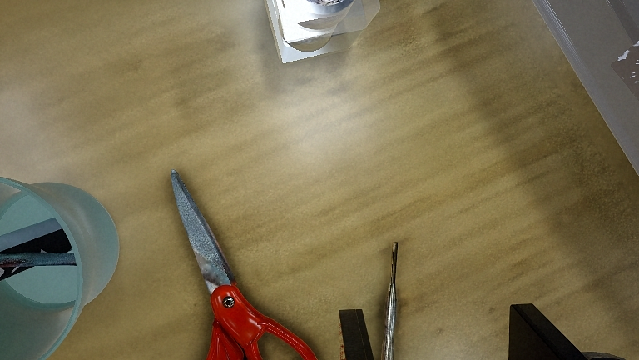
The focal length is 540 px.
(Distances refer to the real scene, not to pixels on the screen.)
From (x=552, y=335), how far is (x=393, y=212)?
150mm

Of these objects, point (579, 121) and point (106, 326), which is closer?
point (106, 326)

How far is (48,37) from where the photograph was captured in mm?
264

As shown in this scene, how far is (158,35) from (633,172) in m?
0.267

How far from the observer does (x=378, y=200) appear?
28.5 centimetres

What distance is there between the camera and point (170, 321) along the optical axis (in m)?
0.275

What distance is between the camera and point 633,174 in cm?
30.0

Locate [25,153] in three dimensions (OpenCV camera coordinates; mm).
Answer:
(-145, -13, 265)

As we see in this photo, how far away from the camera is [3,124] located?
263 millimetres

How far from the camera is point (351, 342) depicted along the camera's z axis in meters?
0.138

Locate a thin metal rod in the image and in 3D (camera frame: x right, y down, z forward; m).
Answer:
[386,347], at (0.035, 0.087, 0.280)

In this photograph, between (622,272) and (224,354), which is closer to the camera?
(224,354)

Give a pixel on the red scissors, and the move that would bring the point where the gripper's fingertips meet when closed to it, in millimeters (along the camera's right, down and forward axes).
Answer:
[213,262], offset (-88, -7, 105)

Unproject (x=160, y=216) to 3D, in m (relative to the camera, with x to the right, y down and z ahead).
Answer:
(-0.081, 0.018, 0.273)

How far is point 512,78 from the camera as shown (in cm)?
29.0

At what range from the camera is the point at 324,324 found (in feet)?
0.931

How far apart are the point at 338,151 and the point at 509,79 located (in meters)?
0.101

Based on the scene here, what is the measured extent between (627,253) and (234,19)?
0.250 metres
